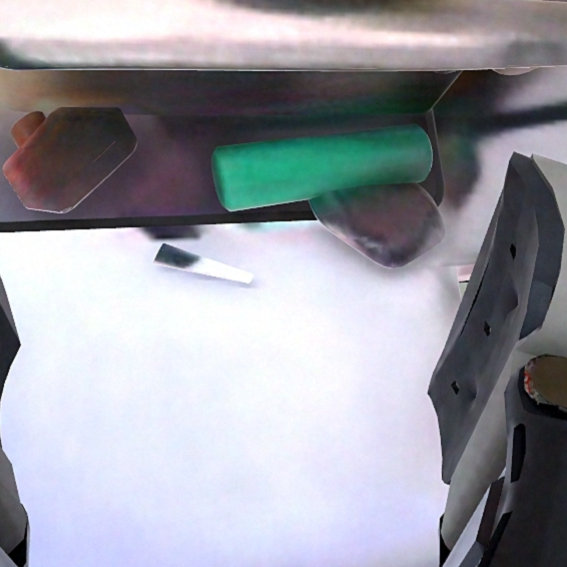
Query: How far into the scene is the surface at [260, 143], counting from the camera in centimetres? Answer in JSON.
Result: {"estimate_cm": 17.6}
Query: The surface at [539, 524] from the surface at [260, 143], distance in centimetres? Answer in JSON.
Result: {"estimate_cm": 12.8}
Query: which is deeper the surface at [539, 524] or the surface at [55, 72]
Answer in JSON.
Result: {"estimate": "surface at [55, 72]"}
